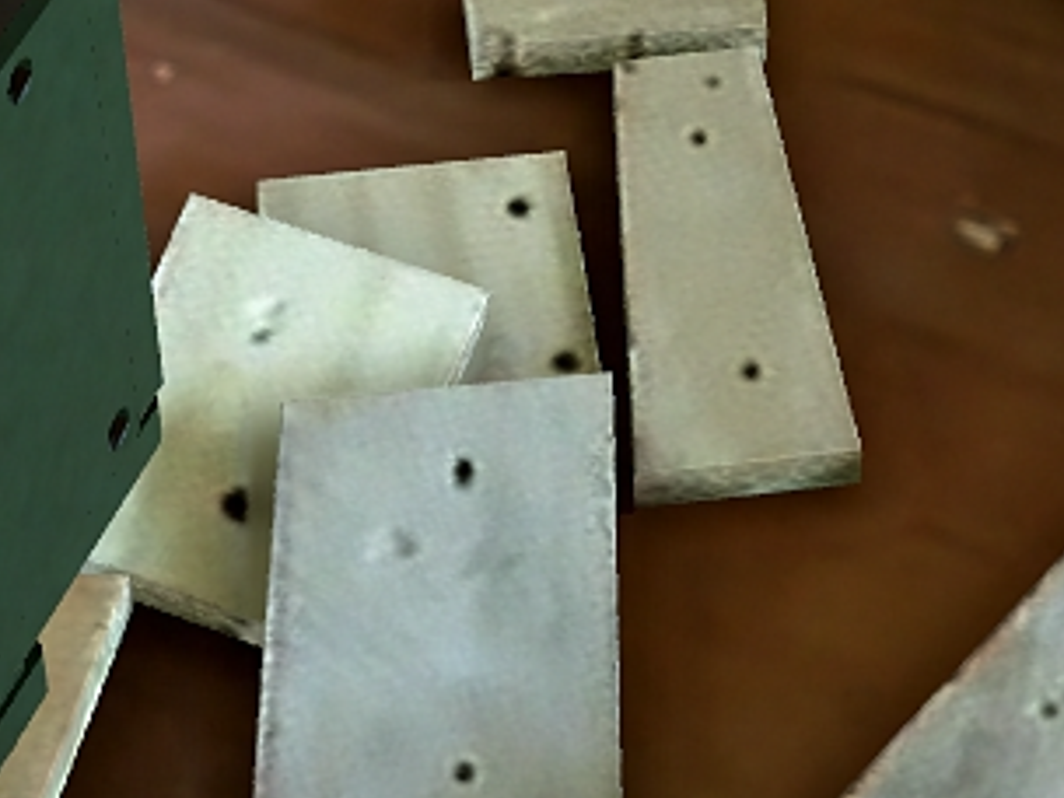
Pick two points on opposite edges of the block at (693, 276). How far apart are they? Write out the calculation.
Actual span: about 2.8 cm
Edges: (623, 284), (811, 263)
Apparent span = sqrt((811 - 623)^2 + (284 - 263)^2) = 189 px
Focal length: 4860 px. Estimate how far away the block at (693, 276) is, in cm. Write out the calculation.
Depth = focal length * actual span / apparent span = 4860 * 2.8 / 189 = 72.0 cm
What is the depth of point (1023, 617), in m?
0.643
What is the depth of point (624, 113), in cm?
72.3
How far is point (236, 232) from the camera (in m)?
0.685
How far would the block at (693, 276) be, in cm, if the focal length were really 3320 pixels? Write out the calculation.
Depth = focal length * actual span / apparent span = 3320 * 2.8 / 189 = 49.2 cm
